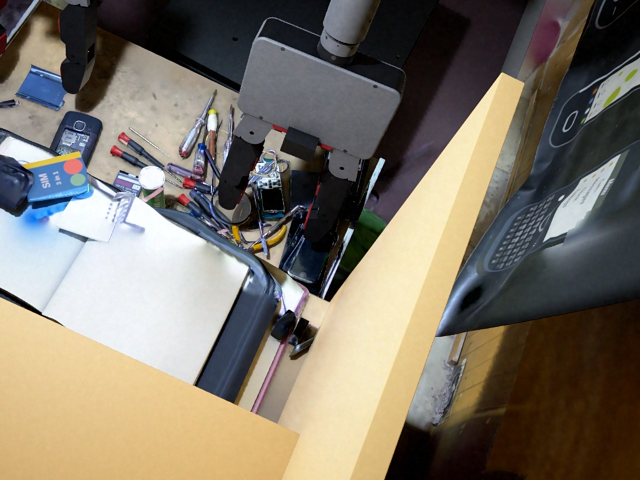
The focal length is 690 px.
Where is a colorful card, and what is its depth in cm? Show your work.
Position in the image: (47, 182)
Endpoints: (33, 181), (86, 171)
Size in pixels = √((86 − 33)² + (181 − 171)²) = 54 px
Real size ≈ 6.1 cm
Depth = focal length × real size ÷ size in pixels = 690 × 6.1 ÷ 54 = 77.9 cm
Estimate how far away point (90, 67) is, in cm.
99.8
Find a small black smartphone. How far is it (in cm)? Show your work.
Position in the image: (309, 262)
Endpoints: (298, 249), (326, 261)
Size in pixels = √((326 − 298)² + (261 − 249)²) = 30 px
Real size ≈ 4.5 cm
Depth = focal length × real size ÷ size in pixels = 690 × 4.5 ÷ 30 = 103.5 cm
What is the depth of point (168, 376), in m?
0.578
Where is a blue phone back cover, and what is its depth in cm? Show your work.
Position in the image: (51, 88)
Endpoints: (24, 80), (64, 95)
Size in pixels = √((64 − 24)² + (95 − 80)²) = 43 px
Real size ≈ 6.5 cm
Depth = focal length × real size ÷ size in pixels = 690 × 6.5 ÷ 43 = 104.3 cm
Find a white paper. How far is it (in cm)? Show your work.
Position in the image: (82, 209)
Endpoints: (68, 203), (118, 219)
Size in pixels = √((118 − 68)² + (219 − 203)²) = 52 px
Real size ≈ 6.1 cm
Depth = focal length × real size ÷ size in pixels = 690 × 6.1 ÷ 52 = 80.9 cm
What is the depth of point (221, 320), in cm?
82.6
